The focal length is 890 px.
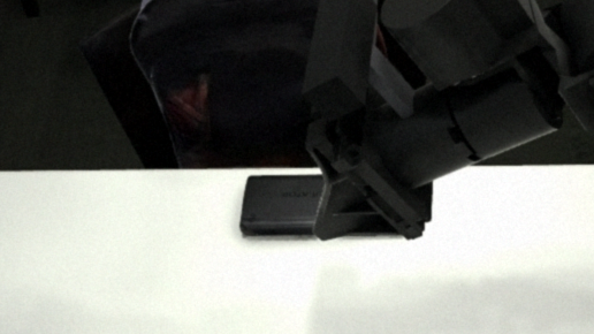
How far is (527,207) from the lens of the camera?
3.145ft

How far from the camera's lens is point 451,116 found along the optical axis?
52.2 cm

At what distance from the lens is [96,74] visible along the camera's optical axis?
4.034ft

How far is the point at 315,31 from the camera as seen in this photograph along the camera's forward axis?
20.62 inches

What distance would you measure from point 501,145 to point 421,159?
0.049 meters

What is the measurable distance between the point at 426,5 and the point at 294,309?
47.6 centimetres

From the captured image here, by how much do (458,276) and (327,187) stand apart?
0.358 meters

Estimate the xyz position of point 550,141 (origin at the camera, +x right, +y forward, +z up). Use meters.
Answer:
(0.620, 2.135, 0.064)

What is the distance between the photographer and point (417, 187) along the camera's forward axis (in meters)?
0.574

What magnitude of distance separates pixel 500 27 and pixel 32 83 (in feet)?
7.140

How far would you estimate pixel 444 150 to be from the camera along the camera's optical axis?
52.9cm

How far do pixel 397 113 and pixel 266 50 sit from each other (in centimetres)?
50.5

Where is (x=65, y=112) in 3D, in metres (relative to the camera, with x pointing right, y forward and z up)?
(-0.599, 2.377, 0.141)

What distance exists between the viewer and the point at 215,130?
1.094 meters

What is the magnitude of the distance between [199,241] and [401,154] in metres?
0.463

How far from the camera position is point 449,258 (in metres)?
0.914

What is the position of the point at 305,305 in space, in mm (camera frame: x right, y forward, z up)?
(9, 885, -139)

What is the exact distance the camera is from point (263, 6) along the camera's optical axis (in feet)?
3.348
